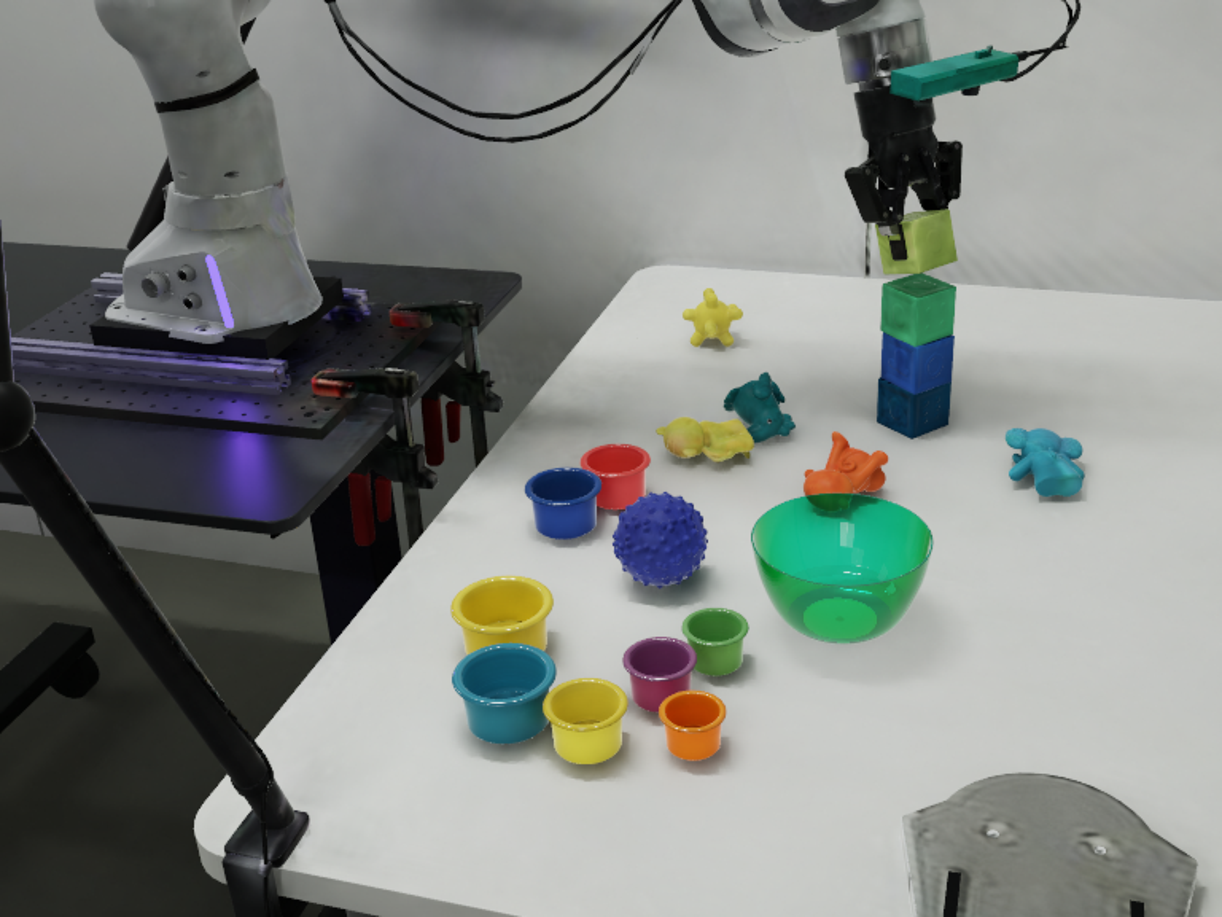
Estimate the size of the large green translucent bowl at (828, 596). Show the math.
True span ≈ 13.7 cm
Opposite edges: (757, 569), (927, 569)
Apparent span = 927 − 757 = 170 px
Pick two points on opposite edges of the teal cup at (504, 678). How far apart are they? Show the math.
True span ≈ 8.3 cm
Opposite edges: (504, 643), (504, 743)
Apparent span = 743 − 643 = 100 px
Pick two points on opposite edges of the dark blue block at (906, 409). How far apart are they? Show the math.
True span ≈ 7.7 cm
Opposite edges: (876, 407), (949, 412)
Apparent span = √((949 − 876)² + (412 − 407)²) = 73 px
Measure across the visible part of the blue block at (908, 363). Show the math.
True span ≈ 7.4 cm
Opposite edges: (881, 363), (952, 365)
Apparent span = √((952 − 881)² + (365 − 363)²) = 71 px
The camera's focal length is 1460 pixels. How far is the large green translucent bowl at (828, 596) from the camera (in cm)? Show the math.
Distance = focal length × true span ÷ apparent span = 1460 × 13.7 ÷ 170 = 117.7 cm
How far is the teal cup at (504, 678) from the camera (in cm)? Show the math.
Distance = focal length × true span ÷ apparent span = 1460 × 8.3 ÷ 100 = 121.2 cm
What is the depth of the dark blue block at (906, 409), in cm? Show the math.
Distance = focal length × true span ÷ apparent span = 1460 × 7.7 ÷ 73 = 154.0 cm
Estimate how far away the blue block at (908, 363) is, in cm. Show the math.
Distance = focal length × true span ÷ apparent span = 1460 × 7.4 ÷ 71 = 152.2 cm
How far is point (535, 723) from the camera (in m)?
1.13
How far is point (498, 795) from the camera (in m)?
1.08
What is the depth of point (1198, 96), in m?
1.74
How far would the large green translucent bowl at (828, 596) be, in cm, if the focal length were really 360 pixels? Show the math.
Distance = focal length × true span ÷ apparent span = 360 × 13.7 ÷ 170 = 29.0 cm
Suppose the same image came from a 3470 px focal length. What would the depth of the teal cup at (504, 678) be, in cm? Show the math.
Distance = focal length × true span ÷ apparent span = 3470 × 8.3 ÷ 100 = 288.0 cm
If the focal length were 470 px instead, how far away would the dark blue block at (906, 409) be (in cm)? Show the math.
Distance = focal length × true span ÷ apparent span = 470 × 7.7 ÷ 73 = 49.6 cm
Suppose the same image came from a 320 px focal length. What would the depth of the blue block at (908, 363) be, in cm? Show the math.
Distance = focal length × true span ÷ apparent span = 320 × 7.4 ÷ 71 = 33.4 cm
